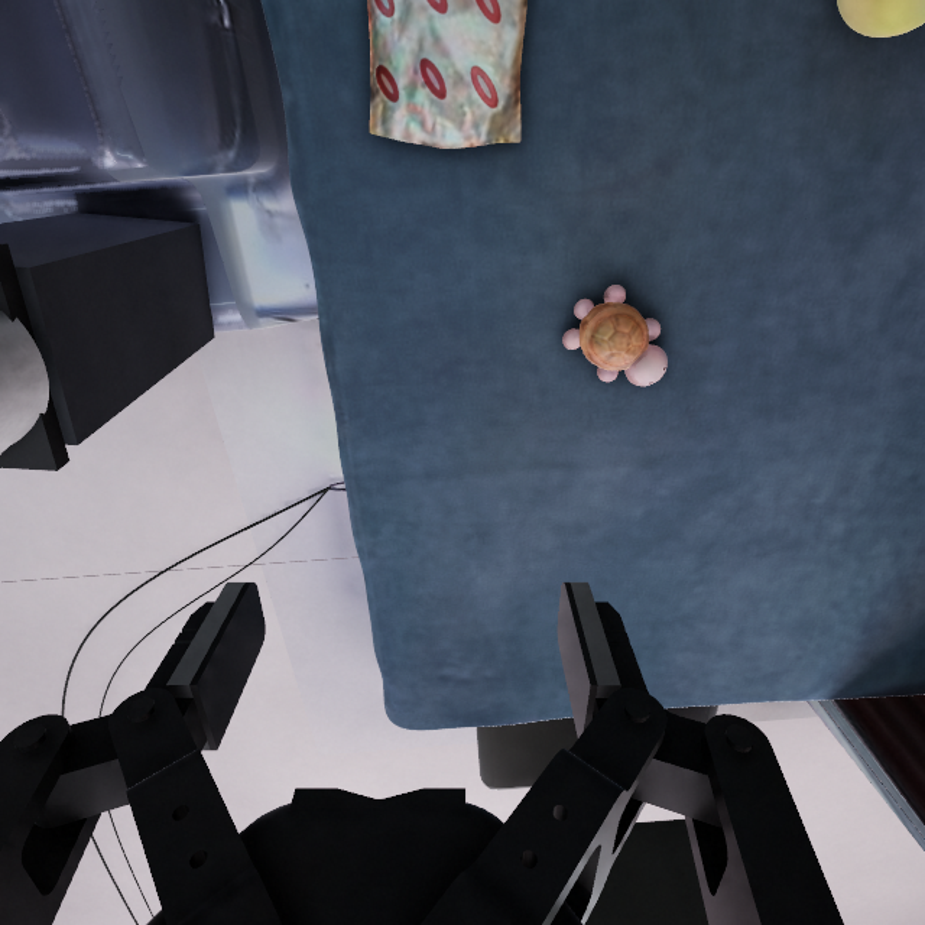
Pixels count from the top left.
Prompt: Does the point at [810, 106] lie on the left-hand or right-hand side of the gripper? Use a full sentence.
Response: To reach the point at [810, 106], the hand has to go right.

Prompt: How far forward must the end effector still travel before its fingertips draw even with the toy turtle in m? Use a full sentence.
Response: The fingertips would draw even with the toy turtle after a forward move of 0.266 m.

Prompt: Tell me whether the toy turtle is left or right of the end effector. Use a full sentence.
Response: To reach the toy turtle, the hand has to go right.

